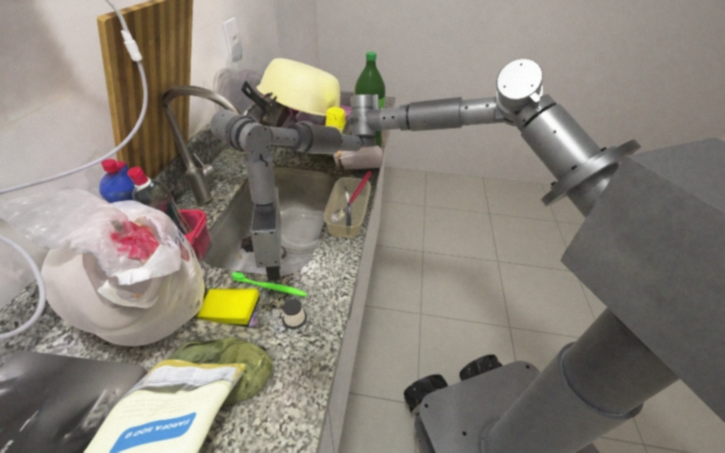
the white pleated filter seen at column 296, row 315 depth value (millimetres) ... 673
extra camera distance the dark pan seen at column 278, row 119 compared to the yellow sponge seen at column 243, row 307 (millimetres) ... 441
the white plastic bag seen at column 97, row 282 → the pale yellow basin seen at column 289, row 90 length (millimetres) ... 792
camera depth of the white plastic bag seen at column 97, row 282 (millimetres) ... 541
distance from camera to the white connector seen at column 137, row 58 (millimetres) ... 594
